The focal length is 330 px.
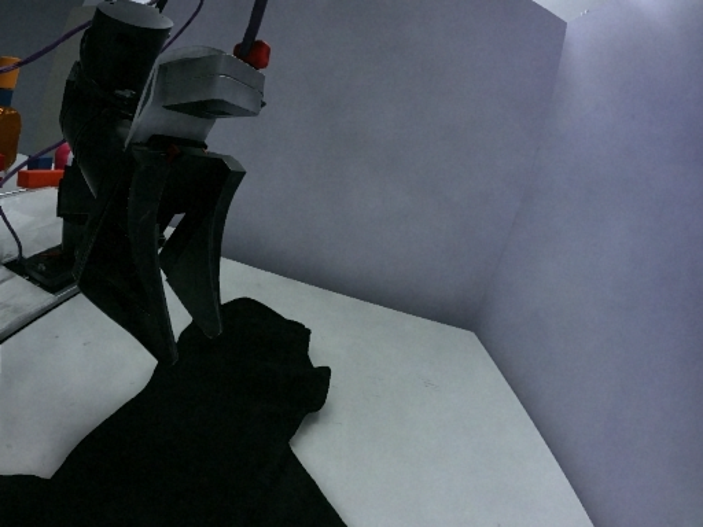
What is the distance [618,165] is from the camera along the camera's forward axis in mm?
396

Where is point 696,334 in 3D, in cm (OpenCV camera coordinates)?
(37.9, 7.8, 21.5)

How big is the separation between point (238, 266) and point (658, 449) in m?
0.743

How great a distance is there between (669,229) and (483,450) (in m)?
0.374

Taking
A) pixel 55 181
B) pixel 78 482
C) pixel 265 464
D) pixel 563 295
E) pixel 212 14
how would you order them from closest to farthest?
pixel 78 482 < pixel 265 464 < pixel 563 295 < pixel 212 14 < pixel 55 181

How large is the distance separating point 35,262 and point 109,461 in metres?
0.343

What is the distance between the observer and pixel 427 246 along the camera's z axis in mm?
722

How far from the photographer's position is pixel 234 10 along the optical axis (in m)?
0.550

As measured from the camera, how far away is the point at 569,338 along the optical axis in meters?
0.435

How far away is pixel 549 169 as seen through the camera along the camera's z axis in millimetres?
598

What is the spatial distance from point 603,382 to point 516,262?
1.165ft

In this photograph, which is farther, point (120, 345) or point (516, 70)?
point (516, 70)

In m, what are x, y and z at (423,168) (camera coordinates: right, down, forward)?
(0.153, -0.202, 0.672)

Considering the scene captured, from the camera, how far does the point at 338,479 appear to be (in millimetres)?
262

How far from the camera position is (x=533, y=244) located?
0.607 metres

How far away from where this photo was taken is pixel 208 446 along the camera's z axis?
23.2 centimetres

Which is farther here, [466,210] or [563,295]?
[466,210]

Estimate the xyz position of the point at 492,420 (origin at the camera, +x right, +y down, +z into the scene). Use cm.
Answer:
(20.5, 22.9, 41.5)

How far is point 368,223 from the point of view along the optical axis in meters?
0.704

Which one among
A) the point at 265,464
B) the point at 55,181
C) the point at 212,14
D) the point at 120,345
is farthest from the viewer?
the point at 55,181

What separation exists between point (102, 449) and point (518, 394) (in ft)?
1.979

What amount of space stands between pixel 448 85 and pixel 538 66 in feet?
0.827

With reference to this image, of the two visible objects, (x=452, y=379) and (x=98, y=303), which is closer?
(x=98, y=303)
